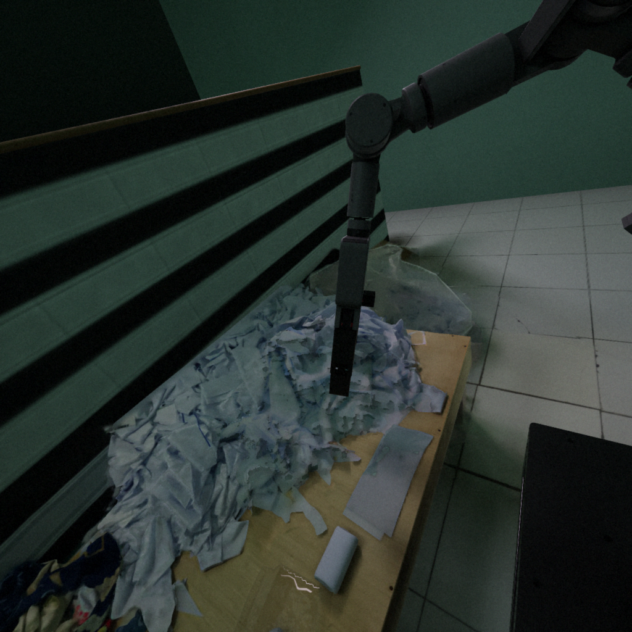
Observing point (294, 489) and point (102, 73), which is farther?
point (102, 73)

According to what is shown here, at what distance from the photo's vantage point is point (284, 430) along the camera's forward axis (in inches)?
26.87

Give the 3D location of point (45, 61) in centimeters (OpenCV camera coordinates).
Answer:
(-58.6, -55.2, 64.6)

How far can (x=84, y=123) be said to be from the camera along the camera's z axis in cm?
71.0

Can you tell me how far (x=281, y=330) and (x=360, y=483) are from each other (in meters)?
0.413

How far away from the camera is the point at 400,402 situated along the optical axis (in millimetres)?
745

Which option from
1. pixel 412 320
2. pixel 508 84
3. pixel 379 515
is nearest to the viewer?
pixel 508 84

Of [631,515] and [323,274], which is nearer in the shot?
[631,515]

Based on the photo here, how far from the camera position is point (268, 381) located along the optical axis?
2.539 feet

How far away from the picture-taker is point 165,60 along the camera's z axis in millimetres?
837

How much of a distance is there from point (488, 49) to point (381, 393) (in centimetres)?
66.4

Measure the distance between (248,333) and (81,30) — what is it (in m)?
0.818

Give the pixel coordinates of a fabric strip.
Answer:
(406, 447)

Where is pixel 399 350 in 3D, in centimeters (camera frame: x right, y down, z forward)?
(23.4, 9.7, 84.0)

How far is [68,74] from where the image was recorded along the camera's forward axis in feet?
2.223

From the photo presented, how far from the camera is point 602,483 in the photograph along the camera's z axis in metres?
0.463

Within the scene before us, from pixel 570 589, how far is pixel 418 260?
1.292 m

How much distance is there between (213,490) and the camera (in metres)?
0.666
